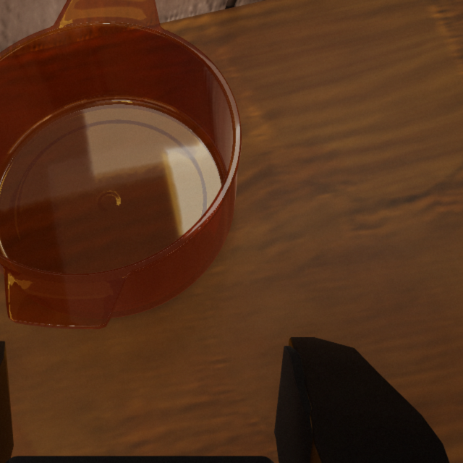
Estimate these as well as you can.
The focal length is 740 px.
**How far is the spot at (69, 351) in front of your fingers, counting only the gripper's forward direction? Use m. Digits only.**
0.07

**How far is the fingertip position from the reddish-brown pot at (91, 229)? Use m. Digits only.**
0.10

**What direction, left or right, puts the gripper in line with the spot at (231, 344)?**
right

**How far away along the pointing direction is the spot at (231, 344) from the gripper fingertips? Use m. Digits only.**
0.06

**Which side of the fingers is the spot at (69, 351) on, and how far over? Use m.**
left: 0.02

